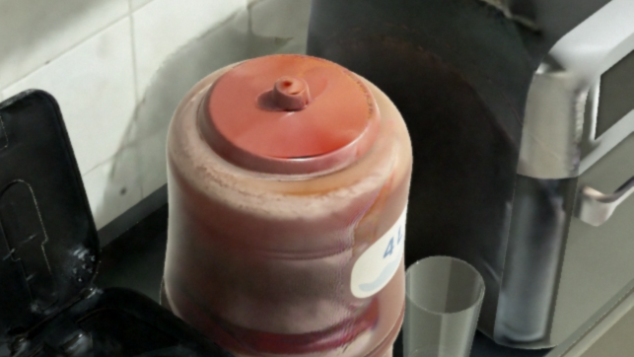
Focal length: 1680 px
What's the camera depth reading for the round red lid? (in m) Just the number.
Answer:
1.29
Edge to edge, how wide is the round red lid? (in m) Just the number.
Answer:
0.14
